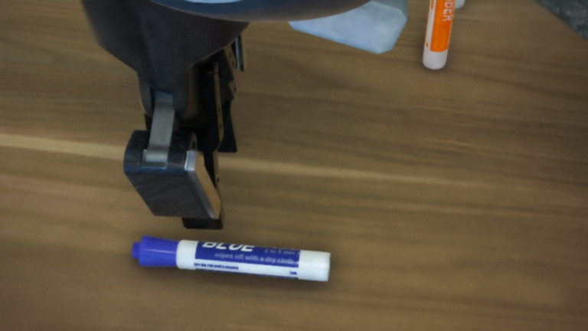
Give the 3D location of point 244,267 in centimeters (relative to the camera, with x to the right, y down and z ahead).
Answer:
(-2.9, 6.0, 48.5)

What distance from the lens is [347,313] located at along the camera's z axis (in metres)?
0.48

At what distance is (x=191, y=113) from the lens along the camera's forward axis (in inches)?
14.02

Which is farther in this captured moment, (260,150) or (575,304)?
(260,150)

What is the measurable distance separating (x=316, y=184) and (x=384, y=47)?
26.1 centimetres

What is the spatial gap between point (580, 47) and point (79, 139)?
0.38 metres

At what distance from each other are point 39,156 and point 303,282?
8.26 inches

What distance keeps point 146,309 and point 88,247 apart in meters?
0.06

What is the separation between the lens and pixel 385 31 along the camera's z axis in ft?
0.92

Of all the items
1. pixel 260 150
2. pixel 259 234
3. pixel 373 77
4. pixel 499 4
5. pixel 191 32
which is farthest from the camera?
pixel 499 4

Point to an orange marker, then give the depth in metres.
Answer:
(430,60), 0.599 metres

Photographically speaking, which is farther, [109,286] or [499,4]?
[499,4]

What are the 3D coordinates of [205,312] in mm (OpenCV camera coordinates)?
(-52, 87, 480)

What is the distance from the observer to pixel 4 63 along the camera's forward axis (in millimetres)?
625

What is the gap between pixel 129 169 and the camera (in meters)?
0.34

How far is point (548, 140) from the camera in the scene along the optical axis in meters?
0.56

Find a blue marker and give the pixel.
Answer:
(234, 257)

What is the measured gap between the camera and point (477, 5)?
65.2cm

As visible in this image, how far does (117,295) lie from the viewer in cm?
49.0
